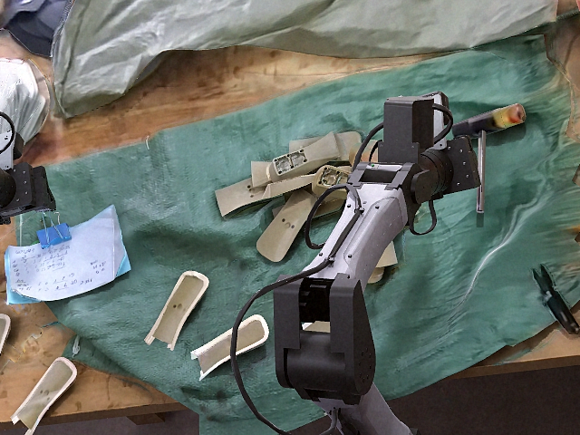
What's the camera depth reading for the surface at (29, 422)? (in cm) 217cm
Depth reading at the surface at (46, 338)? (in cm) 223cm
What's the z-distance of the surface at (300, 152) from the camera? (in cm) 217cm
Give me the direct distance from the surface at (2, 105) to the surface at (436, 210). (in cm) 76cm
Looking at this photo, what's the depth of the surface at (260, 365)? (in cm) 207cm
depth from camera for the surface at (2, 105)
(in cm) 241cm
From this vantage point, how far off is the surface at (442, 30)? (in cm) 222cm
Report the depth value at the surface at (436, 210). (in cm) 209cm
